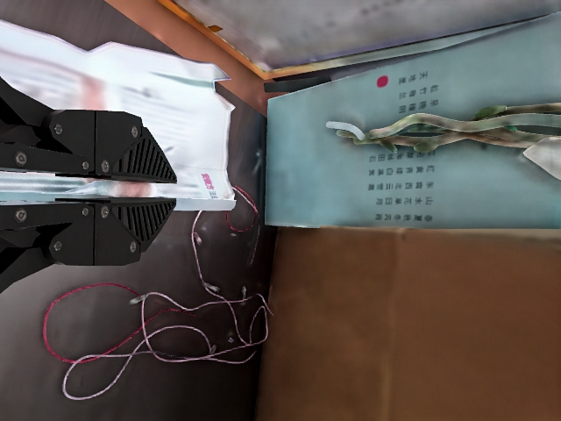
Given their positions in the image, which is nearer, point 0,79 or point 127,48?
point 0,79

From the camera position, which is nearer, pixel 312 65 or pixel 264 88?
pixel 312 65

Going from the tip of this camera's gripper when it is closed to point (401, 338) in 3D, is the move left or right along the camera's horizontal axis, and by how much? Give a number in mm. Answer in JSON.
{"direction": "right", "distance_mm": 159}

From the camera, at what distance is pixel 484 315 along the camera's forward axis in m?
0.203

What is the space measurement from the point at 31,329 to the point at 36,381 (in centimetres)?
3.5

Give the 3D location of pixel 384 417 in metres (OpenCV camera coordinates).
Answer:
(0.073, 0.144, 0.236)

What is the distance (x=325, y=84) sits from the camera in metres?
0.330

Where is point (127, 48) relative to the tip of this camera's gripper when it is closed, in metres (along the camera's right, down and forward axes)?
(-0.038, -0.108, 0.049)

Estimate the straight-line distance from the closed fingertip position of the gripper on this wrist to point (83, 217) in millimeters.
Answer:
82

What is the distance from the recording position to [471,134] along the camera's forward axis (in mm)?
230

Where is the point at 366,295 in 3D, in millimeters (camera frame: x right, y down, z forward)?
(67, 66, 264)

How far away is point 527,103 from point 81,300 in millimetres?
331

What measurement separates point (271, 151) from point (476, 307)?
0.250 metres

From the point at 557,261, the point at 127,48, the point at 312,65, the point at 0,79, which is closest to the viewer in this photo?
the point at 0,79

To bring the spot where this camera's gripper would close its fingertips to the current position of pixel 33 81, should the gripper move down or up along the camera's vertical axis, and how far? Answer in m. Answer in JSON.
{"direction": "up", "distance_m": 0.068}

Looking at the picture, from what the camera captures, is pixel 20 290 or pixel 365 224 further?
pixel 365 224

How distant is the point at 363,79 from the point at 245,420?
376mm

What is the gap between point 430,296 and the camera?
224mm

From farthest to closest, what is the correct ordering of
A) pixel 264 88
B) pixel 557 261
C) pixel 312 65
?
pixel 264 88 > pixel 312 65 > pixel 557 261

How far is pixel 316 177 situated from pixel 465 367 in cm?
19.9

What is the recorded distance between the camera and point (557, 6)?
21.7 cm

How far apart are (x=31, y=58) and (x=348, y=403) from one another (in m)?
0.326

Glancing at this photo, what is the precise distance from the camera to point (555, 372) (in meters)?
0.179

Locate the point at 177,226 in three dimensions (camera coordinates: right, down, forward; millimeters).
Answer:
(-91, 14, 299)

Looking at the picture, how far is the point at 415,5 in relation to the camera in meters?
0.245

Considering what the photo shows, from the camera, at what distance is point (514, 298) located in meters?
0.194

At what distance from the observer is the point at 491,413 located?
19.6 cm
